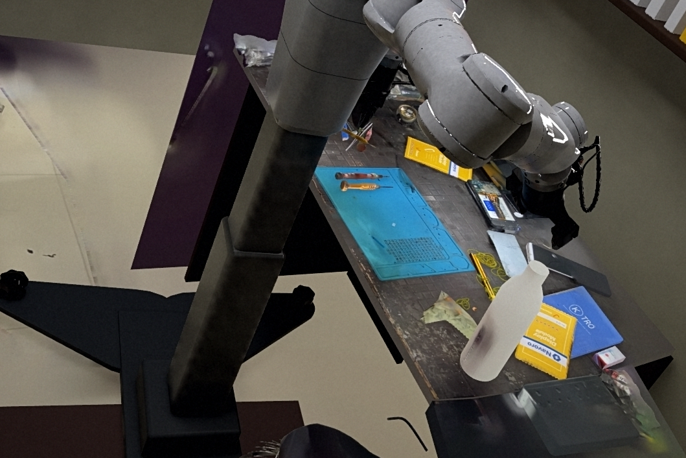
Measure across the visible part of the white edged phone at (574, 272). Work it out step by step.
Physical size ≈ 19.5 cm
Edge pixels: (526, 252), (610, 288)
Size in the image = √((610 - 526)² + (288 - 252)²) = 91 px
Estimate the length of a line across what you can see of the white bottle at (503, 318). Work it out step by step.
Physical size ≈ 6.9 cm
Edge pixels: (488, 308), (525, 332)
Size in the image = √((525 - 488)² + (332 - 308)²) = 44 px
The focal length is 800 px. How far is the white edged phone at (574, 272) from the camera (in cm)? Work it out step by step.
Distance = focal length · physical size / size in the image = 800 · 19.5 / 91 = 171.4 cm
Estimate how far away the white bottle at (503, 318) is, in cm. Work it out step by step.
Distance = focal length · physical size / size in the image = 800 · 6.9 / 44 = 125.5 cm
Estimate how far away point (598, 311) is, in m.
1.618
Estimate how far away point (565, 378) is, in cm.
141.0
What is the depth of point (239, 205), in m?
1.568
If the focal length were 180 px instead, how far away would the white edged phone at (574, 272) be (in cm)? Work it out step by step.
Distance = focal length · physical size / size in the image = 180 · 19.5 / 91 = 38.6 cm
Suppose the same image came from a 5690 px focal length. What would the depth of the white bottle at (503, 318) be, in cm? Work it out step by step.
Distance = focal length · physical size / size in the image = 5690 · 6.9 / 44 = 892.3 cm
